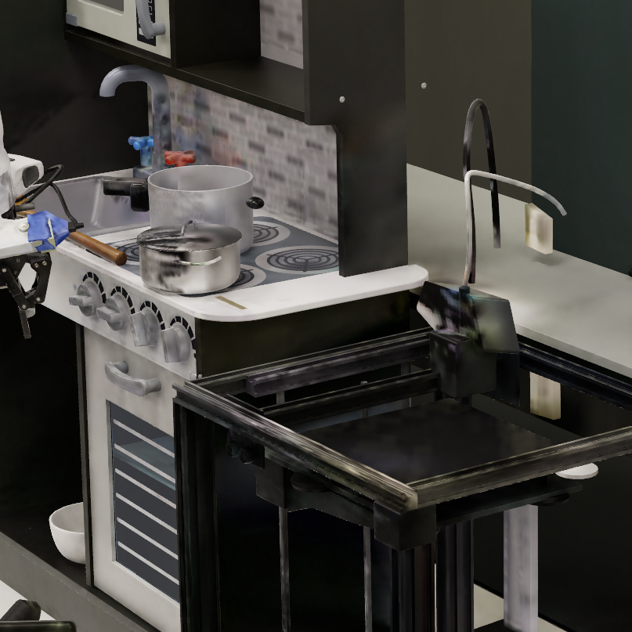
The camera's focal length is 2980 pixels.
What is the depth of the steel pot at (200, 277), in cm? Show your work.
True span: about 11.4 cm
Opposite edges: (139, 267), (240, 264)
Span in pixels = sqrt((240 - 139)^2 + (267 - 264)^2) = 101 px
Distance = focal length * true span / span in pixels = 2980 * 11.4 / 101 = 336.4 cm
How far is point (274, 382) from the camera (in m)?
3.20
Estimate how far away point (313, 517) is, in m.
3.45
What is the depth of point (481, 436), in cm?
313.8
